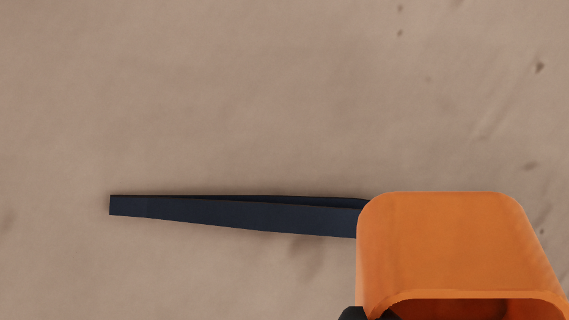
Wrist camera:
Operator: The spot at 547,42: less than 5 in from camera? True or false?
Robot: False.
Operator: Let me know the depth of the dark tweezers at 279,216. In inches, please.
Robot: Approximately 9.8 in.
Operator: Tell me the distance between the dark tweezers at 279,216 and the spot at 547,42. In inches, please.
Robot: Approximately 3.7 in.
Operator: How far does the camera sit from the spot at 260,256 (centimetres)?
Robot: Approximately 26.0 cm.
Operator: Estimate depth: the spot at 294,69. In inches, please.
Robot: Approximately 9.5 in.
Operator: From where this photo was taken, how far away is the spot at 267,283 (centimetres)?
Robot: Approximately 26.4 cm.
